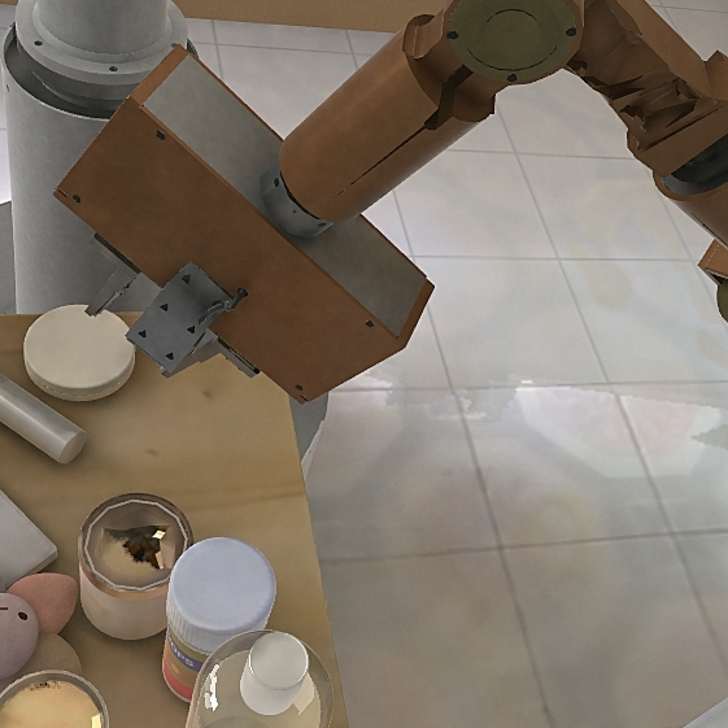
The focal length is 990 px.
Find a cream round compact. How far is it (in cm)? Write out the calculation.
Pixel: (57, 358)
Endpoints: (23, 352), (134, 352)
Size in the image = 134 - 23 = 111 px
Real size ≈ 7.3 cm
Depth = focal length * real size / size in the image = 990 * 7.3 / 111 = 65.1 cm
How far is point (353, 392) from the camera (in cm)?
163.0
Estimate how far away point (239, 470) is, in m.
0.666
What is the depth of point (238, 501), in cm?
65.2
